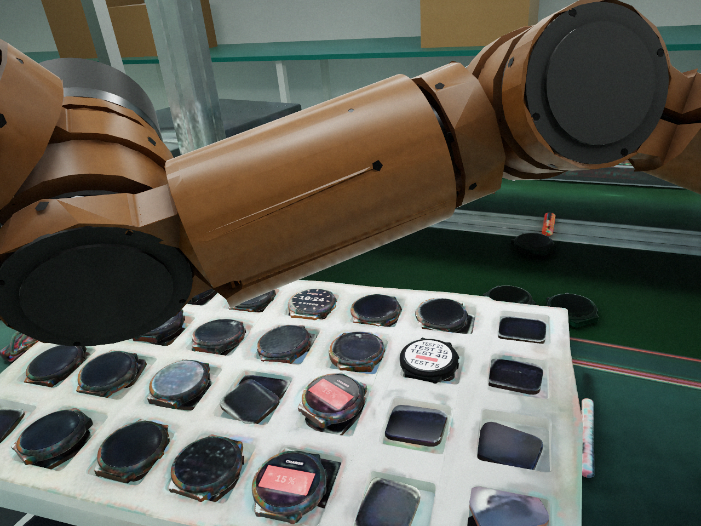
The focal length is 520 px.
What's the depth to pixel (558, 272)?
~0.700 m.

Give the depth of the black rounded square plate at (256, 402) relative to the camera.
~0.457 m.

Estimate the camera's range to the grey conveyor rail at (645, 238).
~0.759 m.

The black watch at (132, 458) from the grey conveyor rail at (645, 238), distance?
~0.720 m.

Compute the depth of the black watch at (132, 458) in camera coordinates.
~0.411 m.

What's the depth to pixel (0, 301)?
~0.251 m.

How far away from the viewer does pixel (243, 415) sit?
~0.447 m.

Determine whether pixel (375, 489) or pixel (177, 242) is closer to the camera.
Pixel (177, 242).

